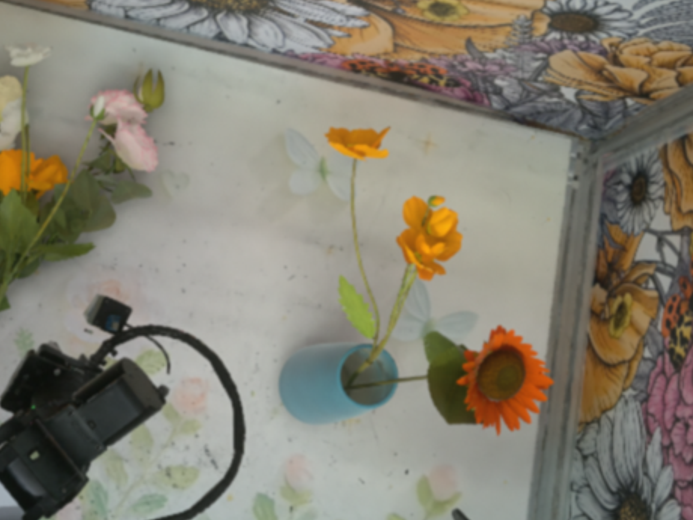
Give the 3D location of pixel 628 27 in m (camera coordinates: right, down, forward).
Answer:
(0.307, -0.252, 1.357)

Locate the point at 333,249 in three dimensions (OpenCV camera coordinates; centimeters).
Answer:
(-1.6, -1.3, 156.0)

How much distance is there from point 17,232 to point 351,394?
0.439 m

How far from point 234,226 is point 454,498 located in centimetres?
43.3

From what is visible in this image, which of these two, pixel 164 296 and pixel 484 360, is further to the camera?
pixel 164 296

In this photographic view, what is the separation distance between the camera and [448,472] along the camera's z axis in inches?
61.46

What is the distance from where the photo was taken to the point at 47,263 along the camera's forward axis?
145.9 centimetres

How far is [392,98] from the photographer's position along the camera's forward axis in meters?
1.611

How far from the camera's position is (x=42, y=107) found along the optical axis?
1.483 meters

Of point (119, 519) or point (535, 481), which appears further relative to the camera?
point (535, 481)

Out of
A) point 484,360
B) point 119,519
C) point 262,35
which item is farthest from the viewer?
point 262,35

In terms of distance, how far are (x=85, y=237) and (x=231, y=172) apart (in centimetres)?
19.4

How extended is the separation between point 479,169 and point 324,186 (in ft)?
0.697

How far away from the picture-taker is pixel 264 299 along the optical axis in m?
1.526

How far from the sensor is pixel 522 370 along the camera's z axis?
3.730 feet

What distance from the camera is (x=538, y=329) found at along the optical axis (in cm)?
162.3

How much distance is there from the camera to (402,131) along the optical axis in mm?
1608
